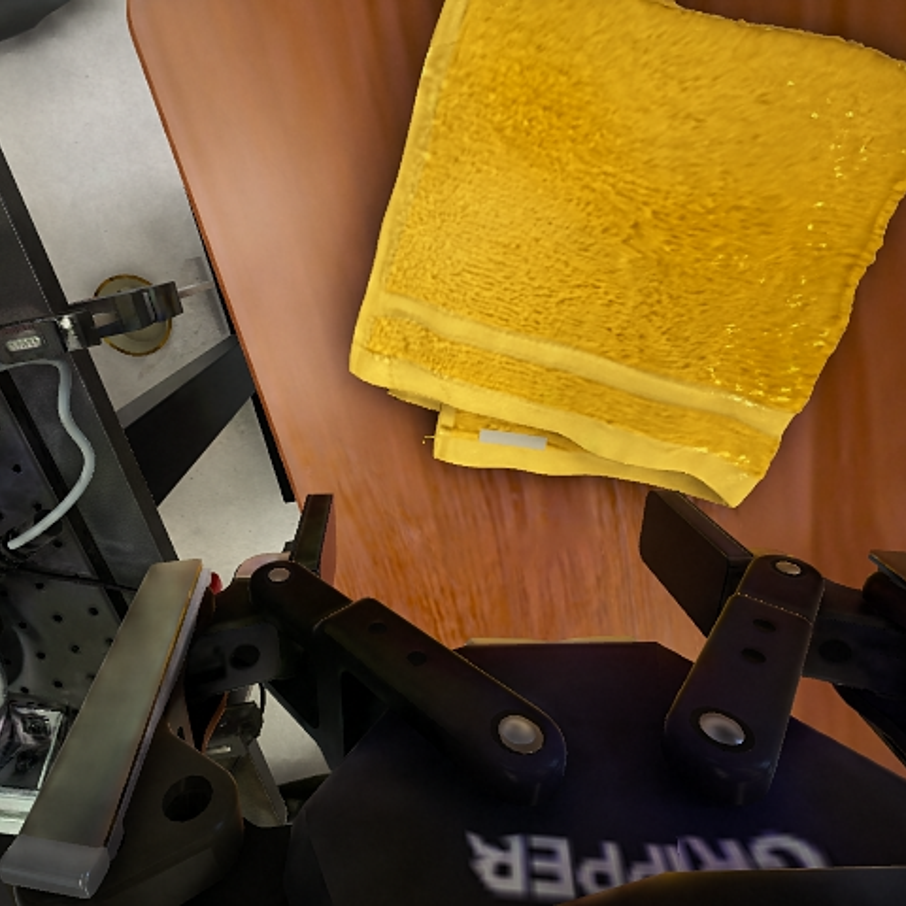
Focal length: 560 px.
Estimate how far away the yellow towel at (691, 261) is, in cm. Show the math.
Actual span: about 17.8 cm
Opposite edges: (394, 184), (852, 303)
Span in pixels = sqrt((852 - 394)^2 + (303 - 184)^2) = 473 px
Depth = focal length * actual span / span in pixels = 560 * 17.8 / 473 = 21.1 cm
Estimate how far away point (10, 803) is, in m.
0.361
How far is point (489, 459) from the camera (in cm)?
25.3
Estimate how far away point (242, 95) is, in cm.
21.4
